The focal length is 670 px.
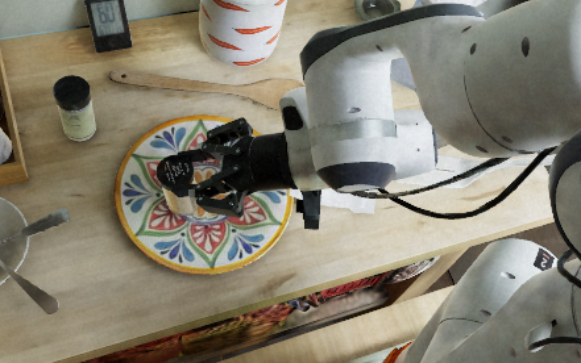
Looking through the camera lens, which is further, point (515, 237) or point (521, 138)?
point (515, 237)

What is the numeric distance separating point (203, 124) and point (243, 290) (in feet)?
0.904

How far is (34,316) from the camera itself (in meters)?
0.920

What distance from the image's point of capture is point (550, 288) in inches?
20.17

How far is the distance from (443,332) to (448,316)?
0.019 metres

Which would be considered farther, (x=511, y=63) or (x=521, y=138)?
(x=521, y=138)

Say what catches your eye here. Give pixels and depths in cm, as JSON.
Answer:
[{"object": "small black timer", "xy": [111, 34], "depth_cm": 110.4}, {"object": "wooden spoon", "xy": [260, 91], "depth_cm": 113.2}, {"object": "white utensil crock", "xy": [252, 23], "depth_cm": 104.9}]

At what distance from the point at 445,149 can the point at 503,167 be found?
104 mm

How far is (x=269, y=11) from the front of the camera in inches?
40.84

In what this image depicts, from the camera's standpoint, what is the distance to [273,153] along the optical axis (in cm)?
83.6

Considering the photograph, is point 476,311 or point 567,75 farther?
point 476,311

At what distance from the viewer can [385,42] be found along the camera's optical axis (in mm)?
626

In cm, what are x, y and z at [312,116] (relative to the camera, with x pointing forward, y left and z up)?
(72.8, -2.5, 7.1)

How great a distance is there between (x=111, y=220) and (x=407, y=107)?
537 millimetres

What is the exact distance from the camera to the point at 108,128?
106.5 centimetres

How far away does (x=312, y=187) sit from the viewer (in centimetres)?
83.7

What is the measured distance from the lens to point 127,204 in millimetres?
993

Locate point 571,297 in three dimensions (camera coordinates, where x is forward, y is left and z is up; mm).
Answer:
(482, -206, -86)
